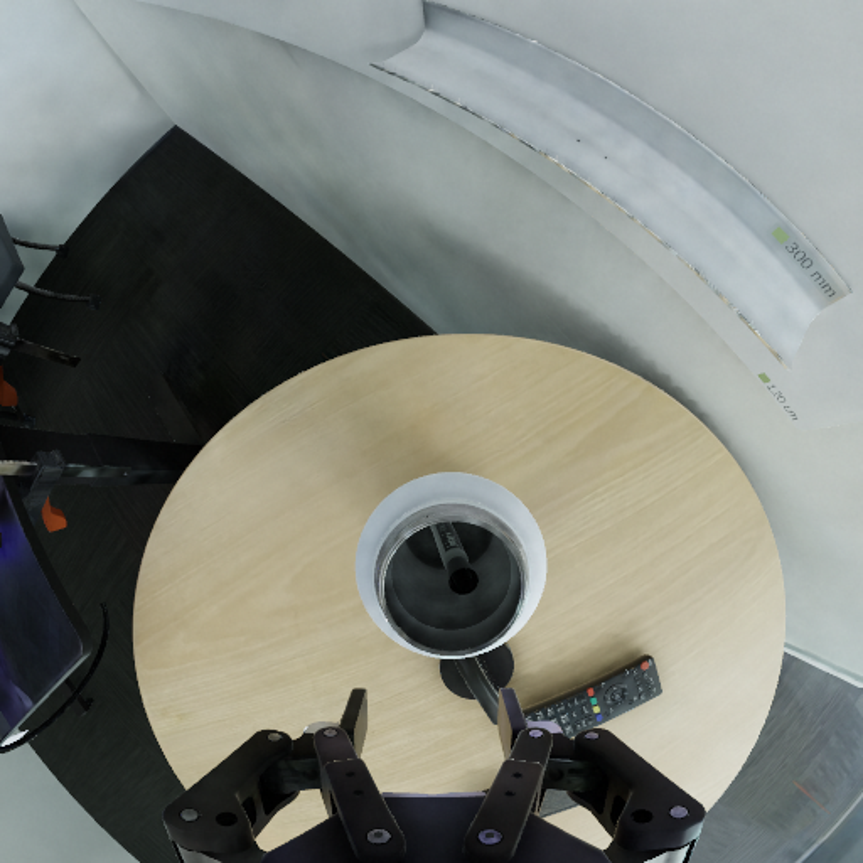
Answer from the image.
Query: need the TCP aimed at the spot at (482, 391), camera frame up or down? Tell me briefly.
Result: Go up to aim at the spot at (482, 391).
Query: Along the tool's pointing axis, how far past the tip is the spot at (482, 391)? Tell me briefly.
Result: About 21.4 cm along the axis.
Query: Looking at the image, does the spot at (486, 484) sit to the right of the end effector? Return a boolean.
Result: true
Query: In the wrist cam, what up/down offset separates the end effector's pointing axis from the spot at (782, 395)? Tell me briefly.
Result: Moving 15.5 cm up aligns it.
